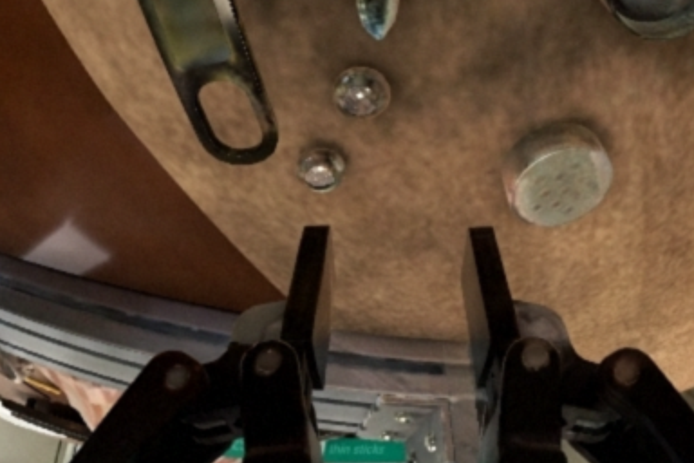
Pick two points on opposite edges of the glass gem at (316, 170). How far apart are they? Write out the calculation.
Actual size: about 1.8 cm
Endpoints: (294, 170), (344, 170)
Size in the image = 344 - 294 = 50 px
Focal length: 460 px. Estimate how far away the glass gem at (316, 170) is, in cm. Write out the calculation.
Depth = focal length * actual size / size in the image = 460 * 1.8 / 50 = 16.6 cm
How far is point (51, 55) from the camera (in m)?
0.132
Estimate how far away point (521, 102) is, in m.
0.148
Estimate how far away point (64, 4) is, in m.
0.119
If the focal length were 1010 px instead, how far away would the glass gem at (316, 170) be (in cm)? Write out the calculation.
Depth = focal length * actual size / size in the image = 1010 * 1.8 / 50 = 36.4 cm
